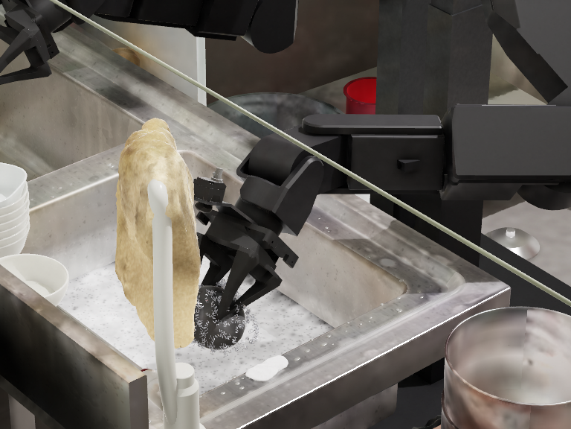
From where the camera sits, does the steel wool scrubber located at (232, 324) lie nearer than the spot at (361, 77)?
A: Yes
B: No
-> A
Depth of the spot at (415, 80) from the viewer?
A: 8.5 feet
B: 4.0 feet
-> A
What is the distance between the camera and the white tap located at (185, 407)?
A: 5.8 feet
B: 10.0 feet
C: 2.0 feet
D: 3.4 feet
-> A
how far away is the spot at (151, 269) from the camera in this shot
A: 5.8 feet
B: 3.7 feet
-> A
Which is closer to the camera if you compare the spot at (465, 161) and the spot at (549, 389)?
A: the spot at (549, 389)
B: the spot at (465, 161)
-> A
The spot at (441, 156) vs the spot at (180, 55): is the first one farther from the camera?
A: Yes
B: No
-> B
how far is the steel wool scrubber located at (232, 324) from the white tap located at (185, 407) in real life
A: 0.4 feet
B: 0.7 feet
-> B
